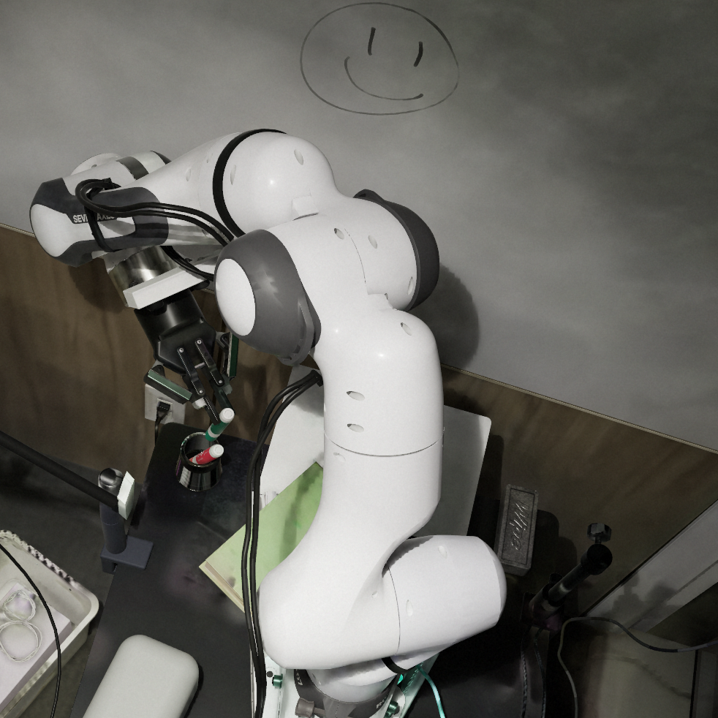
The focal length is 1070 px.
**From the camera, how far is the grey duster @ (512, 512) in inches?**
~60.6 in

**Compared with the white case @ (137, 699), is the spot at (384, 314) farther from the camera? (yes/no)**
no

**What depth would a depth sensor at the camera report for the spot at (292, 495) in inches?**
~56.5 in

